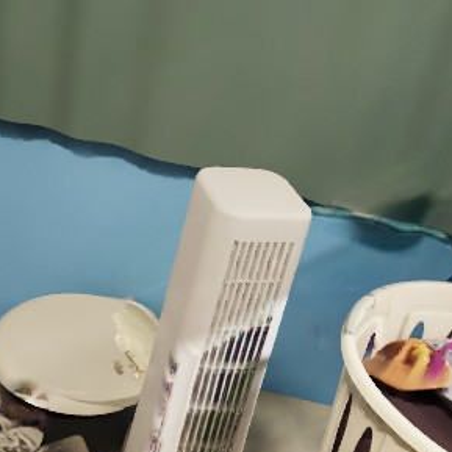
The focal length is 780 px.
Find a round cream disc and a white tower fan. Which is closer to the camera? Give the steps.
Round cream disc: pixel (30, 349), depth ≈ 141.4 cm
White tower fan: pixel (171, 426), depth ≈ 97.6 cm
Comparison: 97.6 < 141.4
Answer: white tower fan
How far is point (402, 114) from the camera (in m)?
1.430
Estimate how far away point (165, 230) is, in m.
1.601
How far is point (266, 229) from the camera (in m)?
0.859
